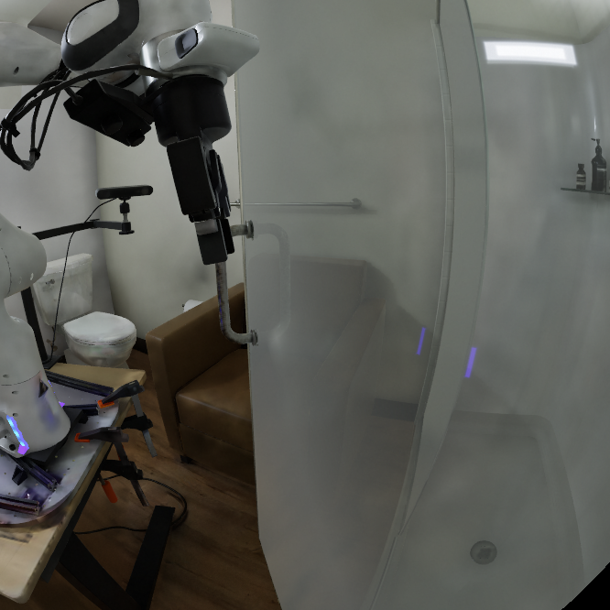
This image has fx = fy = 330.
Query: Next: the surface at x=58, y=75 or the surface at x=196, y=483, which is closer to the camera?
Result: surface at x=58, y=75
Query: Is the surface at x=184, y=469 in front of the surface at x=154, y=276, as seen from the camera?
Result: Yes.
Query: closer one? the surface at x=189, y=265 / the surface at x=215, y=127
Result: surface at x=215, y=127
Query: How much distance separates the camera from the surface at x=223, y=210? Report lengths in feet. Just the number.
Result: 1.1
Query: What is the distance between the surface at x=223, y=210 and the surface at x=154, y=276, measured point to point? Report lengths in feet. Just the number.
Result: 6.4
